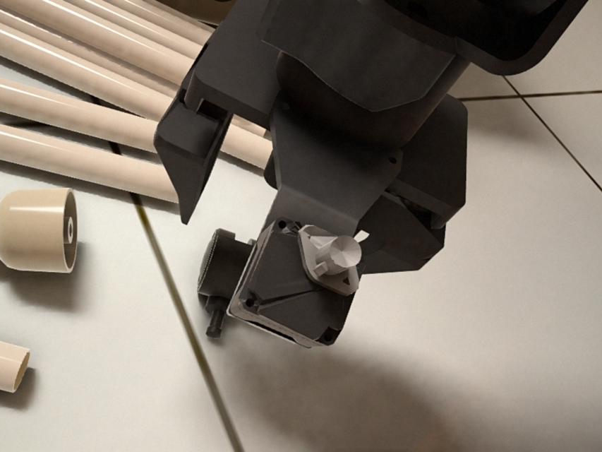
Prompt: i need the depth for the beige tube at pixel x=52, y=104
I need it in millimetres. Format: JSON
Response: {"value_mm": 334}

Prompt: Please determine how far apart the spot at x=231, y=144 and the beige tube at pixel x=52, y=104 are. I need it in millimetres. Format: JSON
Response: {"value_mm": 109}

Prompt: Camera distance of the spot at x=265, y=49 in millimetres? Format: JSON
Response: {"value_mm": 206}

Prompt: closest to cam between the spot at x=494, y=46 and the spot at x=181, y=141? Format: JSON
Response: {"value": "spot at x=494, y=46"}

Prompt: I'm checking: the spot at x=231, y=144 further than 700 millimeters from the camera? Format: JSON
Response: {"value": false}

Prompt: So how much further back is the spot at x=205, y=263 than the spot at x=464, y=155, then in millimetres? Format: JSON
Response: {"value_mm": 80}

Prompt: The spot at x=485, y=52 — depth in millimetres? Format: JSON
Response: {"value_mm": 160}

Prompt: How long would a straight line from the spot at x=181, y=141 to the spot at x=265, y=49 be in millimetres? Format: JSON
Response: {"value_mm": 44}

